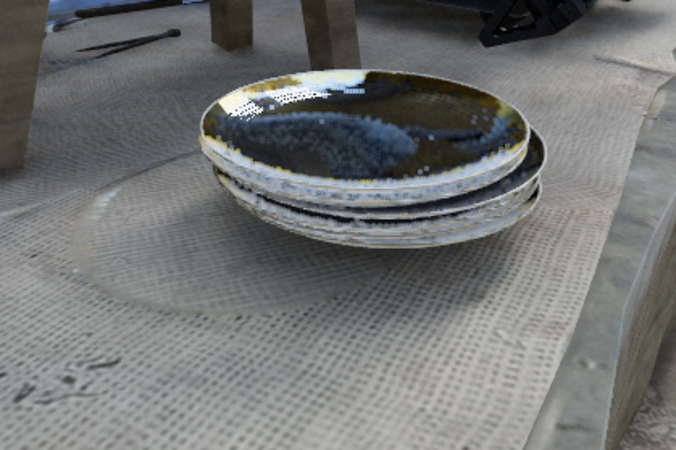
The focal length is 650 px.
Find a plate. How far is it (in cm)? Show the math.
Location: (265, 139)
Edges: (200, 131), (530, 131)
Apparent size = 530 - 200 = 330 px
True size ~ 20.6 cm
Distance from the camera = focal length * true size / apparent size = 650 * 20.6 / 330 = 40.6 cm
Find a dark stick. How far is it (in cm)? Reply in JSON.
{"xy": [134, 7], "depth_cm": 115.1}
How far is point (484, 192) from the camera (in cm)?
38.2
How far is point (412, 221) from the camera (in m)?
0.377
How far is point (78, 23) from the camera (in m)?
1.037
